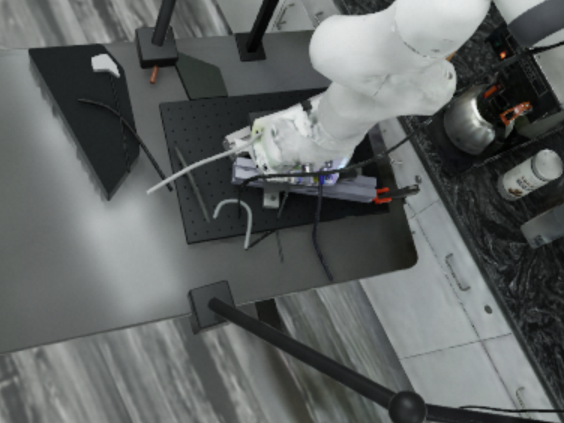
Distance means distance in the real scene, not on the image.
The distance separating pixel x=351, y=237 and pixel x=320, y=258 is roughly 0.09 m.
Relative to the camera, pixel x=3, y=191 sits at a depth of 1.32 m.
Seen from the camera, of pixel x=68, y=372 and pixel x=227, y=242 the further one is pixel x=68, y=372.
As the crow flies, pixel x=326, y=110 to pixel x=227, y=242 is 0.35 m.
